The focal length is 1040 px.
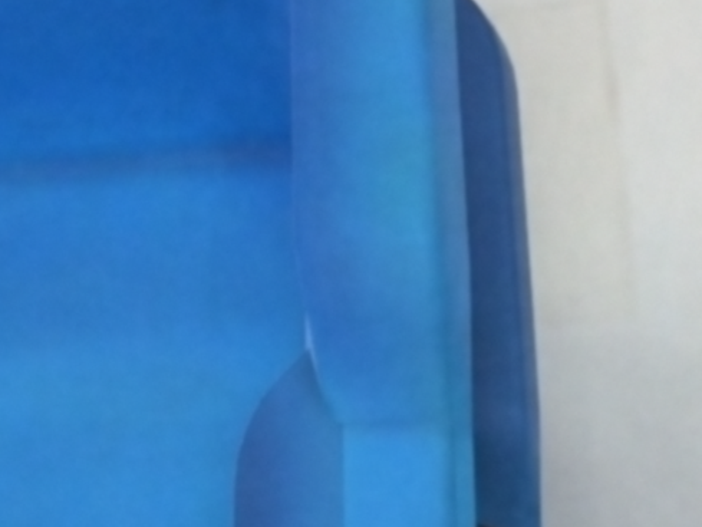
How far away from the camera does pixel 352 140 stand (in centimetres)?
7.7

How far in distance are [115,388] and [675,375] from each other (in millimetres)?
110

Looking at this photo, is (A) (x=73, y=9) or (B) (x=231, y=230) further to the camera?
(B) (x=231, y=230)

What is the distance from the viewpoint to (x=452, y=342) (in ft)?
0.258

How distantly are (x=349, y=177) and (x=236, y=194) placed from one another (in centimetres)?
9.2

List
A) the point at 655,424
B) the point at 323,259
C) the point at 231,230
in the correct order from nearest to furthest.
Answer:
the point at 323,259
the point at 231,230
the point at 655,424

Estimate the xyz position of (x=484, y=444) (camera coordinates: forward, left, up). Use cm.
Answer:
(13.6, -1.7, -2.4)

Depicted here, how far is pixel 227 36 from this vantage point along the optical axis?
145mm

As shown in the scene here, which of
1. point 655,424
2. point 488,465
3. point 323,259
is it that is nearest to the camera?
point 323,259

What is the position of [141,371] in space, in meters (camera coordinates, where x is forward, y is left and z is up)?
(0.161, 0.033, -0.017)

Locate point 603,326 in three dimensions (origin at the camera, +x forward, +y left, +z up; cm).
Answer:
(21.2, -5.1, -1.3)

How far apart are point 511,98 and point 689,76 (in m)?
0.088

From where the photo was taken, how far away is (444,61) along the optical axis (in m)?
0.084

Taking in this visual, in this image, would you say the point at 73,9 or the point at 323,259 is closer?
the point at 323,259

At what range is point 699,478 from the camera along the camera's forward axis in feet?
0.652

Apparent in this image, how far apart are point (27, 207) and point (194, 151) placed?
0.101 feet

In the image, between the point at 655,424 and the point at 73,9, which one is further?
the point at 655,424

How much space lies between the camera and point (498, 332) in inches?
5.36

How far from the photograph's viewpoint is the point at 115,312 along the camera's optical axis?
6.51 inches

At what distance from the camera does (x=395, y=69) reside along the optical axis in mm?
78

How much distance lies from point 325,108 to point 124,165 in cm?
10.0

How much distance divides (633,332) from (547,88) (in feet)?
0.190

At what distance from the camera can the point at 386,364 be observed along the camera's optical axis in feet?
0.257
